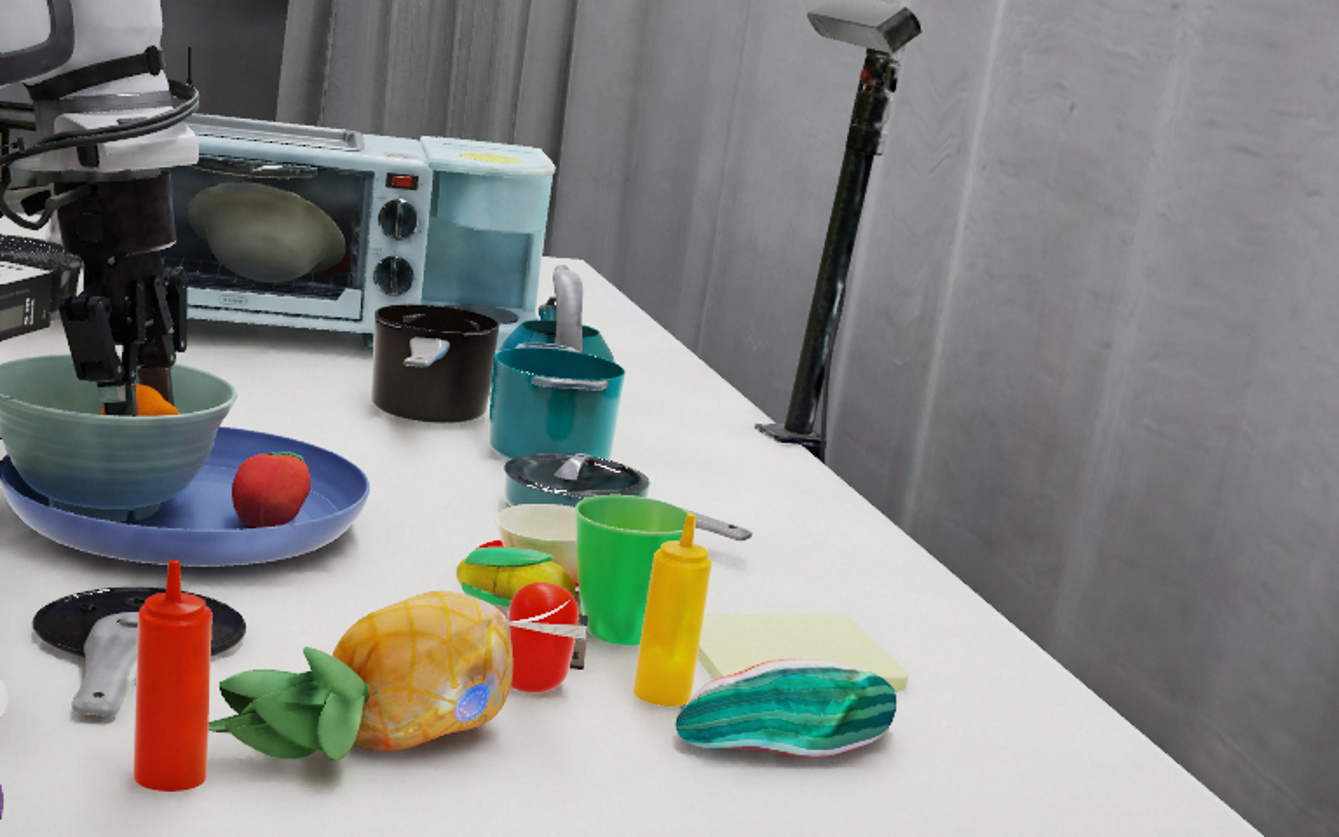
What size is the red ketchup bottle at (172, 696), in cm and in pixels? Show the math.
True size ≈ 11.6 cm
Edge pixels: (169, 791), (177, 559)
Size in pixels = √((177 - 169)² + (791 - 559)²) = 232 px
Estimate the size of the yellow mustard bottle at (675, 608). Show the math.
True size ≈ 11.7 cm
Edge pixels: (660, 706), (690, 512)
Size in pixels = √((690 - 660)² + (706 - 512)²) = 196 px
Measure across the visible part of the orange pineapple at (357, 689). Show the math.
True size ≈ 18.3 cm
Edge pixels: (228, 733), (556, 624)
Size in pixels = √((556 - 228)² + (733 - 624)²) = 346 px
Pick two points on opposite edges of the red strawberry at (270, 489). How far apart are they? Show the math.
True size ≈ 5.3 cm
Edge pixels: (232, 489), (309, 489)
Size in pixels = 309 - 232 = 77 px
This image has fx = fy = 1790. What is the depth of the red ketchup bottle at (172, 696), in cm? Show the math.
Distance = focal length × true size / size in pixels = 1790 × 11.6 / 232 = 89.5 cm
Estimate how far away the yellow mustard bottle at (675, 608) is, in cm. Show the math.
Distance = focal length × true size / size in pixels = 1790 × 11.7 / 196 = 106.9 cm
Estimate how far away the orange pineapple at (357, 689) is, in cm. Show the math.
Distance = focal length × true size / size in pixels = 1790 × 18.3 / 346 = 94.7 cm
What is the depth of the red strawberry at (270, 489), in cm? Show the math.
Distance = focal length × true size / size in pixels = 1790 × 5.3 / 77 = 123.2 cm
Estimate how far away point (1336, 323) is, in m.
1.319
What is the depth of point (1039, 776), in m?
1.029
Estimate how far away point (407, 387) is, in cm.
158.3
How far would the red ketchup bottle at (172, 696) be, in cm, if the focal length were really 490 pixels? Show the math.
Distance = focal length × true size / size in pixels = 490 × 11.6 / 232 = 24.5 cm
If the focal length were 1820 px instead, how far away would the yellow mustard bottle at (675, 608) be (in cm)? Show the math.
Distance = focal length × true size / size in pixels = 1820 × 11.7 / 196 = 108.6 cm
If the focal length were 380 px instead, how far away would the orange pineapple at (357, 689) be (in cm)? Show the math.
Distance = focal length × true size / size in pixels = 380 × 18.3 / 346 = 20.1 cm
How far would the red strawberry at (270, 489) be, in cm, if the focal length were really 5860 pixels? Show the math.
Distance = focal length × true size / size in pixels = 5860 × 5.3 / 77 = 403.4 cm
